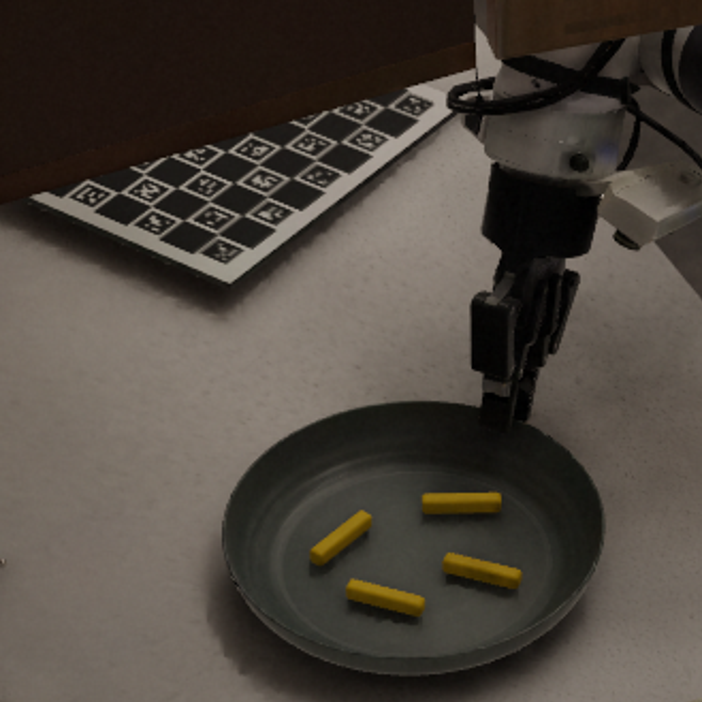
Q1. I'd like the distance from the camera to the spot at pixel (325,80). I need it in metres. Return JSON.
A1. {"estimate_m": 1.9}

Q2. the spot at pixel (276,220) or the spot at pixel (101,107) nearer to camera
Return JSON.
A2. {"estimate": "spot at pixel (101,107)"}

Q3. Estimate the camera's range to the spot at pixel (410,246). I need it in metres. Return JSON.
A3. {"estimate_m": 2.6}

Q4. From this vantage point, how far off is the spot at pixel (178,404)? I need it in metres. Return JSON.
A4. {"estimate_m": 2.5}

